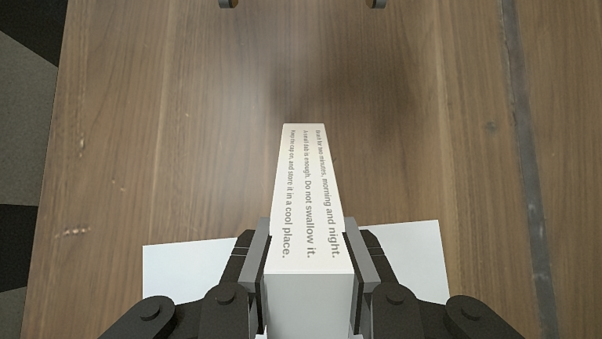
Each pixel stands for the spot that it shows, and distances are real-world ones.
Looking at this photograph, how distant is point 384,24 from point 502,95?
0.462 feet

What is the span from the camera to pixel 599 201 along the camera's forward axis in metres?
0.313

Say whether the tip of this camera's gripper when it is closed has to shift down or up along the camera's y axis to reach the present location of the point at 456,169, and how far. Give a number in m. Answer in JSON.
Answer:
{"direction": "up", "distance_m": 0.030}

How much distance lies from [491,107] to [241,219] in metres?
0.273

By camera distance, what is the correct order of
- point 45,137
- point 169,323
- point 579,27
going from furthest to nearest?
1. point 45,137
2. point 579,27
3. point 169,323

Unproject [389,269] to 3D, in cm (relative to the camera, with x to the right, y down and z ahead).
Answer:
(2.9, 3.2, 10.5)

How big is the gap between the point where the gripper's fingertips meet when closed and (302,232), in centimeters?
1.3

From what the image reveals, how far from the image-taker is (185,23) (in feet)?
1.120

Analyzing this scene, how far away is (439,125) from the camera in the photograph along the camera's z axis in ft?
1.066

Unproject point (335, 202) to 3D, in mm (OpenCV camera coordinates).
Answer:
(14, 13, 135)

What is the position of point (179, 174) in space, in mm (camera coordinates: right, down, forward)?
(-118, 5, 316)

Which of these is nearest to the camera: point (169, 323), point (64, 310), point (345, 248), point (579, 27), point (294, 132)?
point (169, 323)

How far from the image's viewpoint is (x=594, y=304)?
29.8 centimetres

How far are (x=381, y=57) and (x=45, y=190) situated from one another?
357 millimetres

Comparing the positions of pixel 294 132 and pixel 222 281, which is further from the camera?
pixel 294 132

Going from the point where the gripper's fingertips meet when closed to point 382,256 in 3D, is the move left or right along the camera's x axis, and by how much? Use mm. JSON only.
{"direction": "right", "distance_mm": 25}

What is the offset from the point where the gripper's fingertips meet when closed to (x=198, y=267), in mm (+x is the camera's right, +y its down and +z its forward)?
(-97, 61, 173)

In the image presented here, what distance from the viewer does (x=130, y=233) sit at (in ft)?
1.005

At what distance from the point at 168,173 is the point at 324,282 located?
257mm

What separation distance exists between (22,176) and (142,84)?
4.017 feet

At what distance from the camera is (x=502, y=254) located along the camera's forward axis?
0.305 meters

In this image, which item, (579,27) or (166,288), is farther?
(579,27)

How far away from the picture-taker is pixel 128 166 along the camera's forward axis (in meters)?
0.317

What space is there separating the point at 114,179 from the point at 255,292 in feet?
0.907

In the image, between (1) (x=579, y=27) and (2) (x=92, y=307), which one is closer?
(2) (x=92, y=307)

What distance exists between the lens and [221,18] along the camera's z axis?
0.343 meters

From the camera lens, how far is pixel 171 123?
0.324 meters
